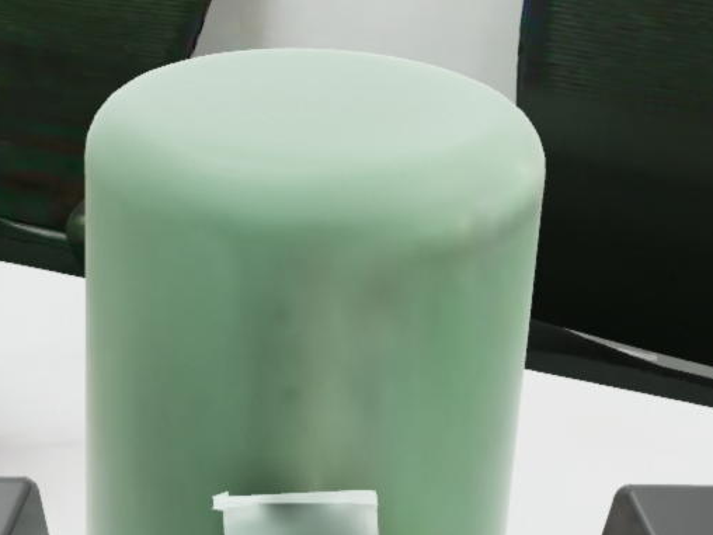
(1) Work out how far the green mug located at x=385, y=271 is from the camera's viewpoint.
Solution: Approx. 0.144 metres
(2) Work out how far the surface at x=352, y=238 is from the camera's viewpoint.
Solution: Approx. 0.140 metres
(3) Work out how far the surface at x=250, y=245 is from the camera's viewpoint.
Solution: Approx. 0.141 metres
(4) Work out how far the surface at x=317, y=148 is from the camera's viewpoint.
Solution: Approx. 0.148 metres
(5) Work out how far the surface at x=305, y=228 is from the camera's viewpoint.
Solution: Approx. 0.139 metres
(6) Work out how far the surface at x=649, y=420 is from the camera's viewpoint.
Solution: Approx. 0.482 metres
